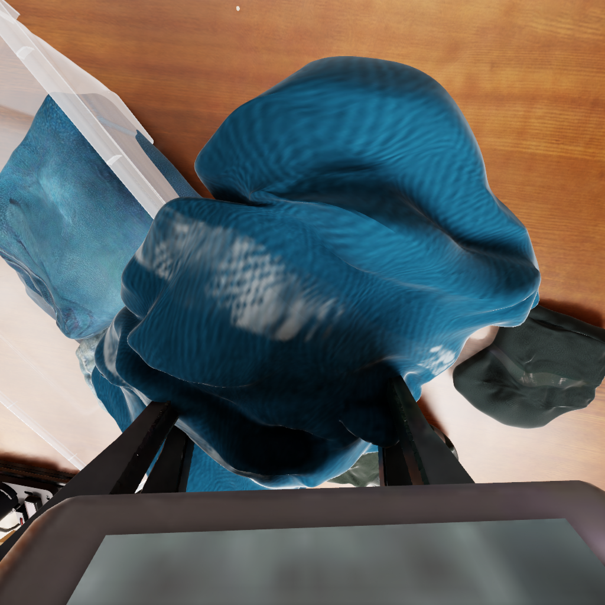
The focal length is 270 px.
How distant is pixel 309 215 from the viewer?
0.233ft

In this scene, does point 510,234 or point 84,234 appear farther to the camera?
point 84,234

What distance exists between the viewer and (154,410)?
91 millimetres

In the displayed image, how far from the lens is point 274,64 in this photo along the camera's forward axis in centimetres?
28.0

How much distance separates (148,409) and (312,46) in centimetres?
35.1

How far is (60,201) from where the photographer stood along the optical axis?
0.283 m

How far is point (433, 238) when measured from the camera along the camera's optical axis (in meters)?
0.067

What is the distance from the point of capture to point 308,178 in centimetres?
6.9

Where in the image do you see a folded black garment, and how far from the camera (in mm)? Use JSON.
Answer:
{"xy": [541, 358], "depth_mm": 317}

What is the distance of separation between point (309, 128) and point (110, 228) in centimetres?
29.4

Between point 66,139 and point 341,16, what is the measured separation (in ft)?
0.939

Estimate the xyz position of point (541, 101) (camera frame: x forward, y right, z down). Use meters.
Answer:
(0.269, 0.237, -0.199)

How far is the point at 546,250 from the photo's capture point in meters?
0.309

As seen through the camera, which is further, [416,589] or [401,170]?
[401,170]

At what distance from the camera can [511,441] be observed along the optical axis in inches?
15.33

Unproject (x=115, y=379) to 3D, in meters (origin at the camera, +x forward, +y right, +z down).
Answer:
(0.110, -0.076, 0.031)

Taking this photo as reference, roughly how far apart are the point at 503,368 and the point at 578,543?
1.309ft

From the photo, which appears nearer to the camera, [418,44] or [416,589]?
[416,589]

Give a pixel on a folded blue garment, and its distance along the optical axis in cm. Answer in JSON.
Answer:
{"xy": [270, 355], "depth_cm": 8.4}
